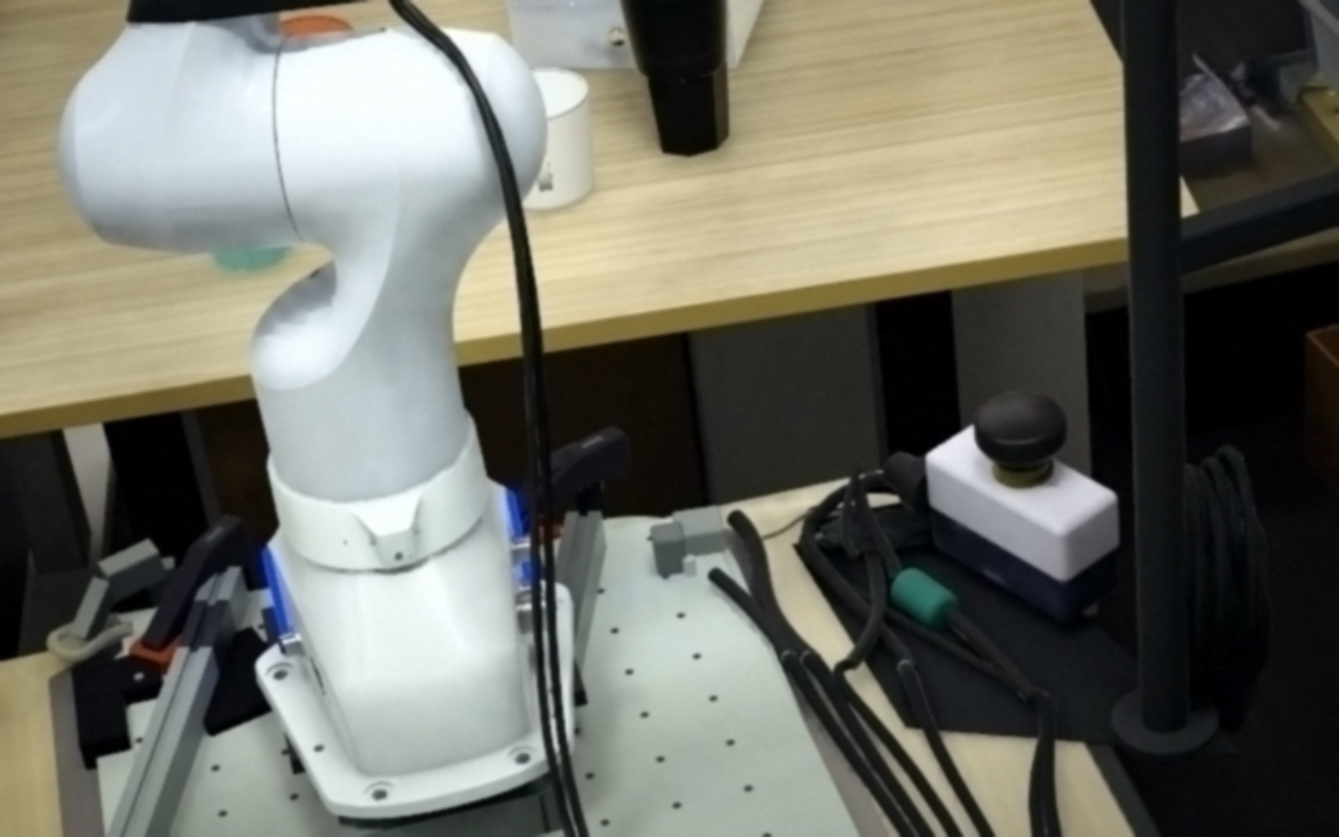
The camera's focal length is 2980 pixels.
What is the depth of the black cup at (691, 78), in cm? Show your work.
Actual span ≈ 6.0 cm
Opposite edges: (640, 78), (727, 78)
Apparent span = 727 − 640 = 87 px
Distance from the camera = focal length × actual span ÷ apparent span = 2980 × 6.0 ÷ 87 = 205.5 cm
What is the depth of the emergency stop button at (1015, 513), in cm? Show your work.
Actual span ≈ 13.1 cm
Opposite edges: (964, 430), (1077, 613)
Apparent span = √((1077 − 964)² + (613 − 430)²) = 215 px
Distance from the camera = focal length × actual span ÷ apparent span = 2980 × 13.1 ÷ 215 = 181.6 cm
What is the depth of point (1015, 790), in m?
1.65
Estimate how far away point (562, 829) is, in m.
1.65
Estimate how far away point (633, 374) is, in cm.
287.5
